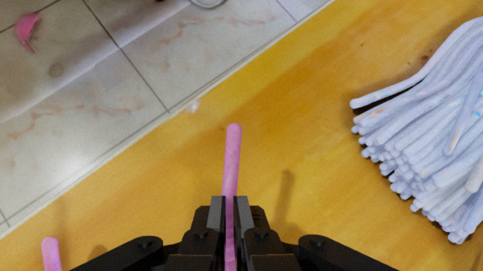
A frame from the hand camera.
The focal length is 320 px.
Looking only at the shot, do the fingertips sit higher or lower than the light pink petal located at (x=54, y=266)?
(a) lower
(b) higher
(b) higher
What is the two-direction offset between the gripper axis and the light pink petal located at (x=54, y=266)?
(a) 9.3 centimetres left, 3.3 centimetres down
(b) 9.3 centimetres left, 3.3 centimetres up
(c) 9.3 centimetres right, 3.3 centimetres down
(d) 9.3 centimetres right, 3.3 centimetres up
(a) 9.3 centimetres left, 3.3 centimetres down
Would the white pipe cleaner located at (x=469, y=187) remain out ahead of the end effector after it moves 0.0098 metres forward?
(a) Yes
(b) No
(a) Yes
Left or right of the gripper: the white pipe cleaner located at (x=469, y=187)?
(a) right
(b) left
(a) right
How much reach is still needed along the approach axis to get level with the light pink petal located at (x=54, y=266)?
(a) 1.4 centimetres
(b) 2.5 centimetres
(a) 1.4 centimetres
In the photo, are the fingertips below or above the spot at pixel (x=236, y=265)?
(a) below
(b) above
(b) above
